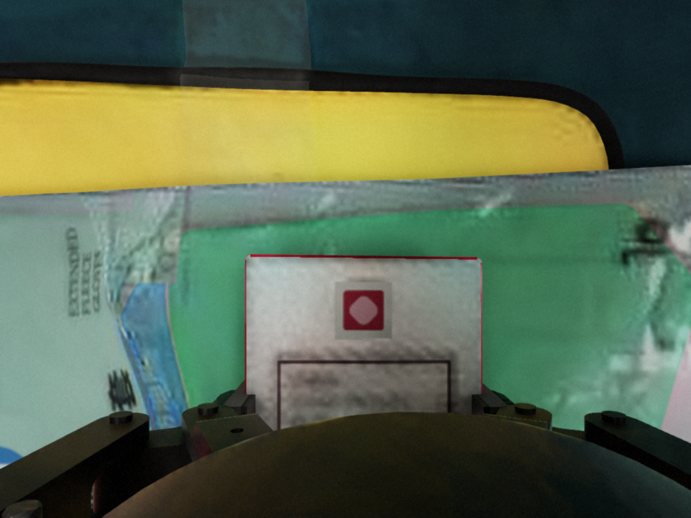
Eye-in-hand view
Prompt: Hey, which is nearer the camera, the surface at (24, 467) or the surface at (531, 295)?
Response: The surface at (24, 467), by the look of it.

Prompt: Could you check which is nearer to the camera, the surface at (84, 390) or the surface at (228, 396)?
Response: The nearer one is the surface at (228, 396).

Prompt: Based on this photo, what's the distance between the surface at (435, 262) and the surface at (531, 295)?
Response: Roughly 6.3 cm.

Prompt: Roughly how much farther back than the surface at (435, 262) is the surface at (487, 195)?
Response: My estimate is 5.2 cm.

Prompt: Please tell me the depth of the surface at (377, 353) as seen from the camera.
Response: Approximately 13.5 cm.

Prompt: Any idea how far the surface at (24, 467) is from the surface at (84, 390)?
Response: Approximately 10.9 cm.

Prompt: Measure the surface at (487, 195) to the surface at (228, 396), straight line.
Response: Somewhere around 12.0 cm.

